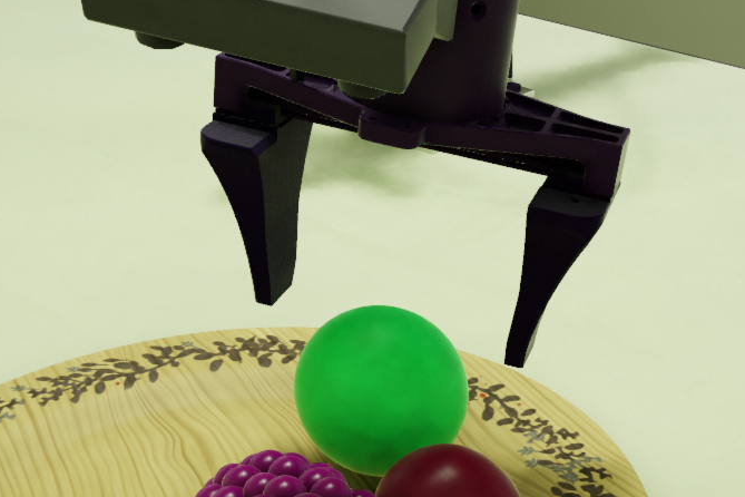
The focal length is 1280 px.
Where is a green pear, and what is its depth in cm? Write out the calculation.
Pixel: (411, 395)
Opposite edges: (301, 424), (456, 349)
Size in the image = √((456 − 301)² + (424 − 349)²) = 172 px
Actual size ≈ 6.5 cm
Distance = focal length × actual size / size in the image = 1280 × 6.5 / 172 = 48.4 cm
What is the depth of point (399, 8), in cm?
32.9
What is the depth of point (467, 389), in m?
0.496
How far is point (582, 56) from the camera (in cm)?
104.7
